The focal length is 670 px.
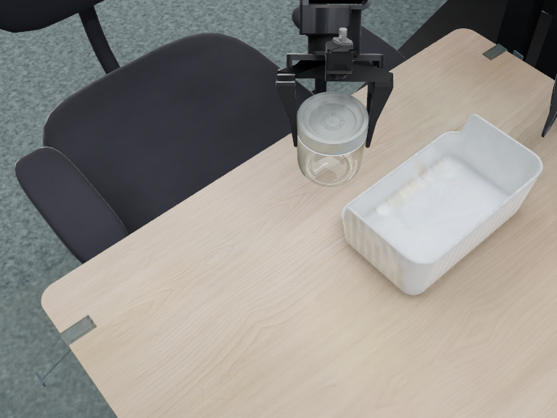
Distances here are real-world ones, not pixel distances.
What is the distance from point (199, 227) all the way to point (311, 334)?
0.216m

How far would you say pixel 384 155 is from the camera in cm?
96.2

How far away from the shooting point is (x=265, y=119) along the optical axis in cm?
123.2

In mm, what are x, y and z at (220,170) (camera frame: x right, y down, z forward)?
(-102, -68, 1162)

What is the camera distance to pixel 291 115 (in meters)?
0.720

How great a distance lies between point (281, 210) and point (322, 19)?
30.2cm

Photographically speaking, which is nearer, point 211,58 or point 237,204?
point 237,204

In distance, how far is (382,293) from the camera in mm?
827

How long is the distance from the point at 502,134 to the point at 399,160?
0.154 m

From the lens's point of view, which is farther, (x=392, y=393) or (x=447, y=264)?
(x=447, y=264)

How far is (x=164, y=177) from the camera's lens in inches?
45.52

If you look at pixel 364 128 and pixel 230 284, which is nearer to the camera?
pixel 364 128

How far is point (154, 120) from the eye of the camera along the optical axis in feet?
4.064

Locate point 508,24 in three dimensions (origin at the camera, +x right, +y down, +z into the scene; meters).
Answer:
(0.474, -0.380, 1.372)

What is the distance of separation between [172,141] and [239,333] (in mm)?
508

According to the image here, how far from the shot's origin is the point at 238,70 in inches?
51.89

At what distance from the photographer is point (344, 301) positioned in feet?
2.696
